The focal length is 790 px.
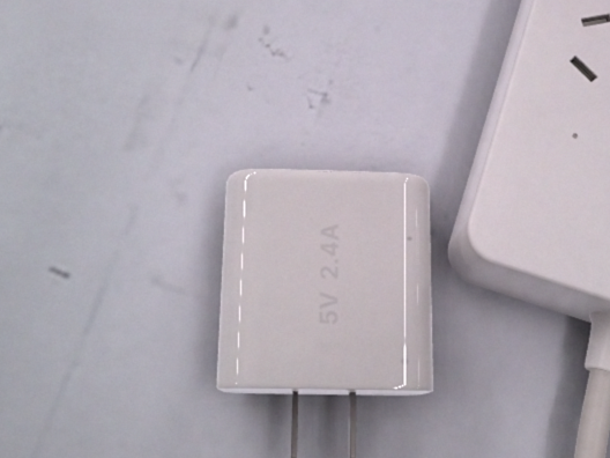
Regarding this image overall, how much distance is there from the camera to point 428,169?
8.26 inches

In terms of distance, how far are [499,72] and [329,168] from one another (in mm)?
55

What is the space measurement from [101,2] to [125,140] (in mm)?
42

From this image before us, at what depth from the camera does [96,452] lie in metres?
0.193

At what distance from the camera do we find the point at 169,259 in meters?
0.204

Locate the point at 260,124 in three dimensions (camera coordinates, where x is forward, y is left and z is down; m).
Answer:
(0.213, 0.012, -0.028)

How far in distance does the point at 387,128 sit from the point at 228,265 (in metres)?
0.064

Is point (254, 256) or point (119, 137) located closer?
point (254, 256)

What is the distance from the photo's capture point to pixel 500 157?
18.3 centimetres

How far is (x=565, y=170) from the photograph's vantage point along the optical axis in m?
0.182

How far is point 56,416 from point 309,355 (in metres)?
0.069

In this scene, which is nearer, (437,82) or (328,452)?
(328,452)

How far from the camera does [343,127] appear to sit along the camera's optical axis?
21.3 centimetres

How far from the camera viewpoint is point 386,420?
194mm

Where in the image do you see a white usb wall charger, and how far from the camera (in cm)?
(298, 238), 17.6 cm

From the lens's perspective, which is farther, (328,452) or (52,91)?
(52,91)

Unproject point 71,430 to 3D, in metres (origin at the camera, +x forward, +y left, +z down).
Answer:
(0.194, 0.057, 0.049)

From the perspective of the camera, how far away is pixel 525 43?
0.190m
